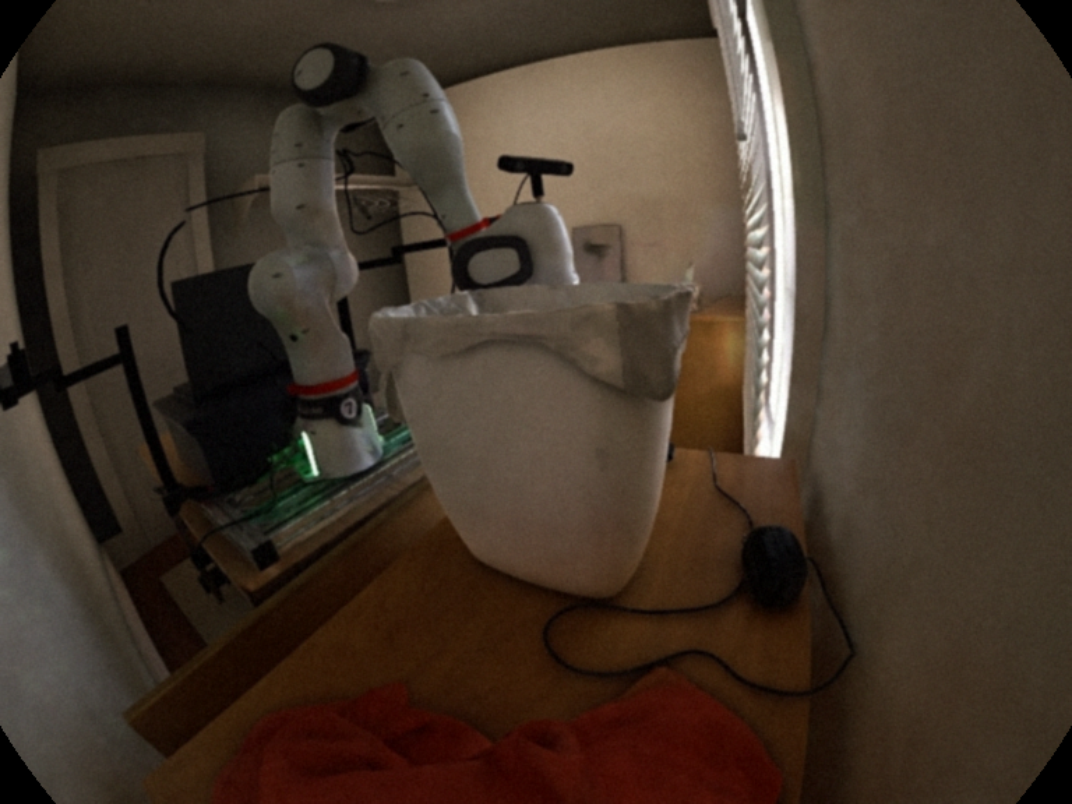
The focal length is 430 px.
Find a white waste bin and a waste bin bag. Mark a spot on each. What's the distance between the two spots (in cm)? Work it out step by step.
White waste bin: pixel (510, 429), depth: about 32.5 cm
Waste bin bag: pixel (598, 337), depth: about 26.2 cm
Gap in the image plane: about 8.4 cm
Depth gap = 32.5 - 26.2 = 6.3 cm
Straight-line distance = sqrt(gap in the image plane^2 + depth gap^2) = sqrt(8.4^2 + 6.3^2) = 10.5 cm
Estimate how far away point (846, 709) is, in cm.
23.8
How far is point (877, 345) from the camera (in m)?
0.333
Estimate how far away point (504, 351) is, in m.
0.296
